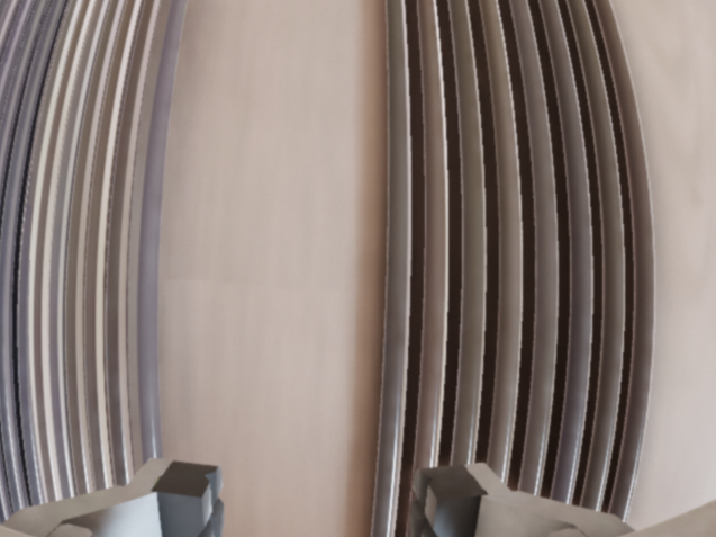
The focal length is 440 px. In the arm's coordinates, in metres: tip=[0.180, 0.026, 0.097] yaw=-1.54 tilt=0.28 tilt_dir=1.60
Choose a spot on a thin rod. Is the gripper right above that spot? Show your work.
Thin rod: pixel (96, 397)
Where the gripper would land: (380, 385)
Error right in the image: about -0.121 m
Error up in the image: about -0.012 m
Image right, in the arm's axes = (cos(yaw), sin(yaw)) = (cos(-1.54), sin(-1.54)) = (0.031, -1.000)
Image up, in the arm's axes = (-sin(yaw), cos(yaw)) = (1.000, 0.031)
Move = error right * image right + error up * image up = -0.121 * (0.031, -1.000) + (-0.012) * (1.000, 0.031) = (-0.016, 0.121) m
Target = tip + move = (0.180, 0.026) + (-0.016, 0.121) = (0.164, 0.147) m
Length of the move = sqrt((-0.016)^2 + 0.121^2) = 0.122 m
Lined up (within 0.02 m)? 0.122 >= 0.02, so no
